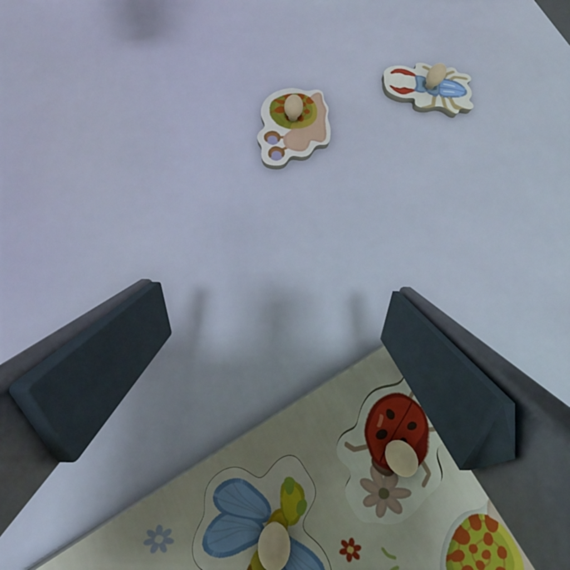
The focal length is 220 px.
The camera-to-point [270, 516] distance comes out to 9.4 cm.
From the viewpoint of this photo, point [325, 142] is 15.1 cm away.
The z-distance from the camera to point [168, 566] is 8.8 cm.
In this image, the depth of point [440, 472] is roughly 10.1 cm.
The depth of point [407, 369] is 6.5 cm.
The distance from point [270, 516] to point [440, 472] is 7.8 cm.
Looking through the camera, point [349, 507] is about 9.6 cm away.
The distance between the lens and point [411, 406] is 10.7 cm.
